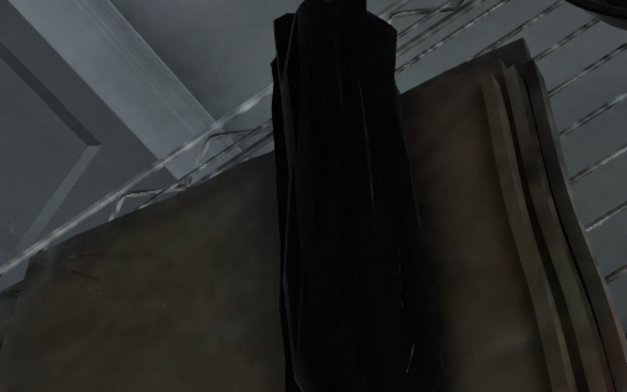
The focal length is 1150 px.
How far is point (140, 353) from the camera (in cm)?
55.6
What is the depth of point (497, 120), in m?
0.506
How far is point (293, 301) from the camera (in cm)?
44.5
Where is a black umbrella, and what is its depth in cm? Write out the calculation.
Pixel: (326, 49)
Edges: (278, 202), (413, 192)
Apparent span = sqrt((413 - 278)^2 + (202 - 192)^2) = 135 px
Actual span ≈ 5.9 cm
Depth = focal length * actual span / apparent span = 1150 * 5.9 / 135 = 50.3 cm
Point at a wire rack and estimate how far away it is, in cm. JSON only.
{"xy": [218, 125], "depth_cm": 69.6}
